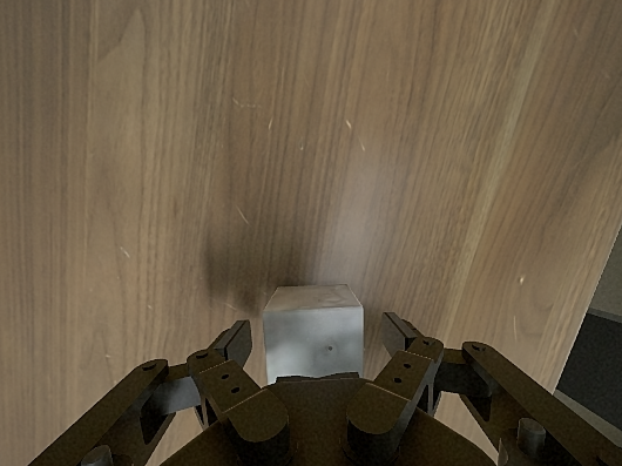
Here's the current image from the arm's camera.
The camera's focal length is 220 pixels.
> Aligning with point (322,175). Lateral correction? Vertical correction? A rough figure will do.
0.00 m to the right and 0.10 m up
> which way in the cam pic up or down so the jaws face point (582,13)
up
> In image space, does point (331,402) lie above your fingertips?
no
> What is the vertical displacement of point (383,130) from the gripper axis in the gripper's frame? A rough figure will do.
0.13 m up
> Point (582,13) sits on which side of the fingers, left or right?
right
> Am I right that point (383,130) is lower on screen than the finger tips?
no
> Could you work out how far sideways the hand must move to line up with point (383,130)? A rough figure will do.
0.05 m to the right
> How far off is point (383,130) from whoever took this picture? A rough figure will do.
0.15 m
